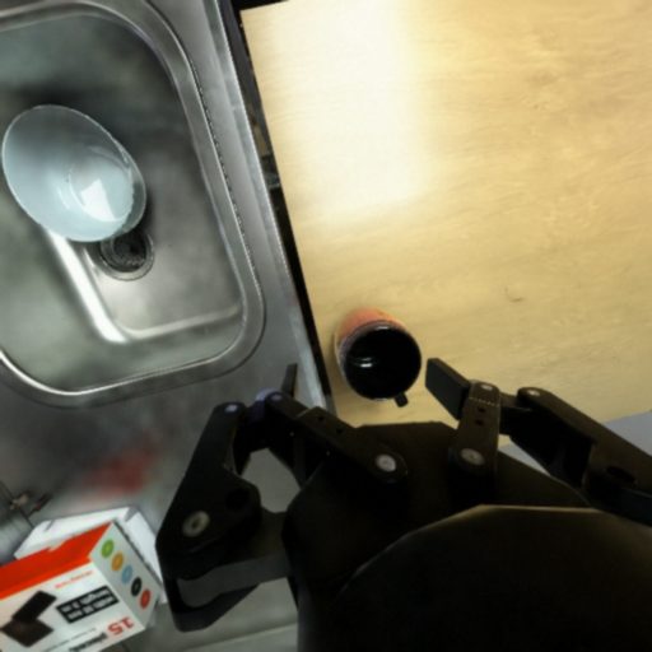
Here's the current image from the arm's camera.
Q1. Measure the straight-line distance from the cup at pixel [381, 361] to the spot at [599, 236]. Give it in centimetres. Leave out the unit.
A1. 35.8

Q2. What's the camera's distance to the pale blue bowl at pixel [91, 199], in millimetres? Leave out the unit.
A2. 410

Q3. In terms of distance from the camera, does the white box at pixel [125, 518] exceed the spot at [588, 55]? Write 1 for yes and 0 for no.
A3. 1

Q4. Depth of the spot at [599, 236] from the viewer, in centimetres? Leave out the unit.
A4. 34.4

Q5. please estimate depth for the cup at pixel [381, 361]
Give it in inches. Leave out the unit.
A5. 13.9

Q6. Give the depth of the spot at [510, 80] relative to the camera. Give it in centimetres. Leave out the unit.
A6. 28.8

